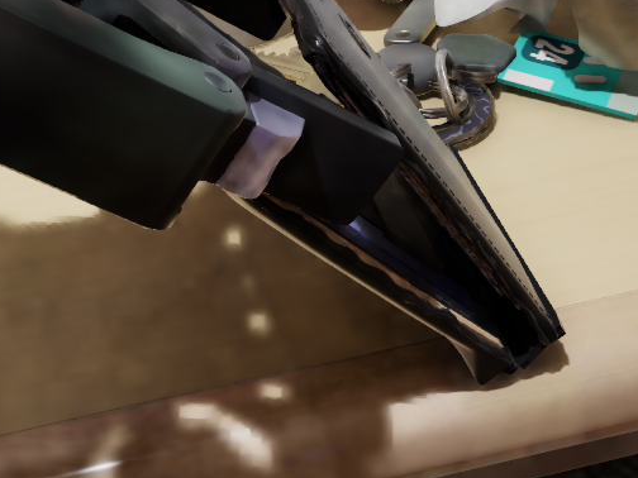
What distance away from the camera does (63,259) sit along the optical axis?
33.0cm

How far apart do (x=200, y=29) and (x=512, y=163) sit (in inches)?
6.67

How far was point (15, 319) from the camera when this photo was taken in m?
0.31

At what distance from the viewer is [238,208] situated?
1.124 ft

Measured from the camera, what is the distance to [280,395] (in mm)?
281

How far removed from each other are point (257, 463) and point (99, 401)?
4.5 centimetres

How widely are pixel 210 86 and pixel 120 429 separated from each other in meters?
0.12

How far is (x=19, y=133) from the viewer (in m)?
0.17

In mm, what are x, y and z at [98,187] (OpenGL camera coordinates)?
(-37, 8, -181)

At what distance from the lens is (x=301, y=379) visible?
285 millimetres

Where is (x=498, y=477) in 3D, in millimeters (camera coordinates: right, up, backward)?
(58, -78, -374)

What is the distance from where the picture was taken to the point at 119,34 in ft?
0.57

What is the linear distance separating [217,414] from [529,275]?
87 mm

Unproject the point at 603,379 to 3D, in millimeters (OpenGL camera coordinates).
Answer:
(70, -35, -285)

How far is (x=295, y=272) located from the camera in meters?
0.32

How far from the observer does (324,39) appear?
21.1cm
